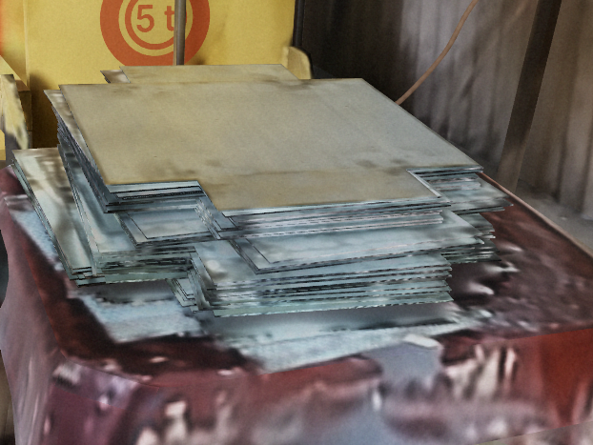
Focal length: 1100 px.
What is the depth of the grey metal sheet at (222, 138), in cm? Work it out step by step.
Actual span ≈ 21.1 cm
Edge pixels: (84, 140), (438, 135)
Span in pixels = sqrt((438 - 84)^2 + (140 - 135)^2) = 354 px
Distance from the camera = focal length * actual span / span in pixels = 1100 * 21.1 / 354 = 65.6 cm
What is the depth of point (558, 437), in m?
0.576
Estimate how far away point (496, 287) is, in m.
0.600
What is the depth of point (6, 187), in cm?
67.4
